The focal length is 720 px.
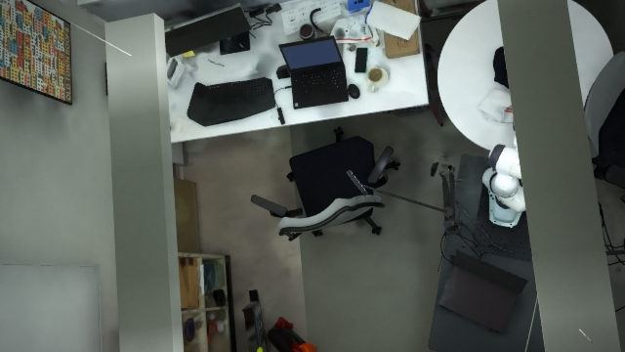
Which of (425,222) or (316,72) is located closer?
(316,72)

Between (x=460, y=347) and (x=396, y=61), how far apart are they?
1.59 m

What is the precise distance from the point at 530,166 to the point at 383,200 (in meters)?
2.92

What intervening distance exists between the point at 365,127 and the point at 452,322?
1.58 meters

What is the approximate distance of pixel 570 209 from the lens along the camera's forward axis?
1765 millimetres

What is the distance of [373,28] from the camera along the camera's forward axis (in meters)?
4.07

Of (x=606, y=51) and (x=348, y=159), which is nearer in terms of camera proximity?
(x=606, y=51)

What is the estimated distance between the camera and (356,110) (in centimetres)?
407.1

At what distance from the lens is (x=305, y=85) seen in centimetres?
416.4

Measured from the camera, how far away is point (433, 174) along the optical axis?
11.475 feet

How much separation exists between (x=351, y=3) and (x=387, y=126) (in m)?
0.97

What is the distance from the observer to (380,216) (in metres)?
4.71

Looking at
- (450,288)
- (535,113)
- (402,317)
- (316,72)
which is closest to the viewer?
(535,113)

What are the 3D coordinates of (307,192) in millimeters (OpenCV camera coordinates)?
(-33, 98, 4375)

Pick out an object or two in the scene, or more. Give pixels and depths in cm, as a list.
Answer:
- paper (295, 22): 424.6 cm
- black laptop (312, 84): 415.4 cm
- desk chair (324, 187): 434.7 cm
- curved keyboard (235, 108): 425.7 cm

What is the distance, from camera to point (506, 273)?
333.5cm

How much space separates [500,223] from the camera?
3.66 meters

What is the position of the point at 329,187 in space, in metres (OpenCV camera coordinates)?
(0.103, 0.068, 4.338)
